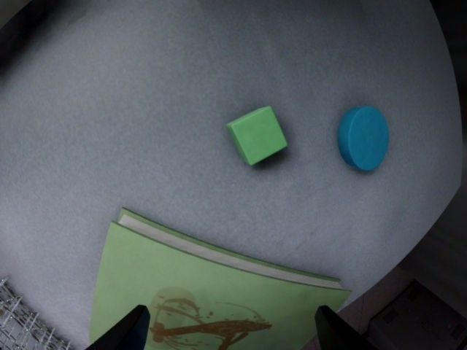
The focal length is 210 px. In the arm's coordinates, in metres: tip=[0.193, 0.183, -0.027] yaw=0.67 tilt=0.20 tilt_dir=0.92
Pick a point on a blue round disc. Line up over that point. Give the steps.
Blue round disc: at (373, 139)
Where the gripper would land: (219, 267)
Error right in the picture ≈ 0.128 m
Error up in the picture ≈ 0.083 m
Picture right, in the arm's axes = (cos(yaw), sin(yaw)) = (cos(0.67), sin(0.67)) = (0.784, 0.621)
Picture up, in the arm's axes = (-sin(yaw), cos(yaw)) = (-0.621, 0.784)
Move = error right · picture right + error up · picture up = 0.128 · (0.784, 0.621) + 0.083 · (-0.621, 0.784) = (0.049, 0.145) m
New position = tip + move = (0.193, 0.183) + (0.049, 0.145) = (0.242, 0.328) m
Length of the move = √(0.049² + 0.145²) = 0.153 m
Already lined up (within 0.02 m)? 0.153 ≥ 0.02, so no
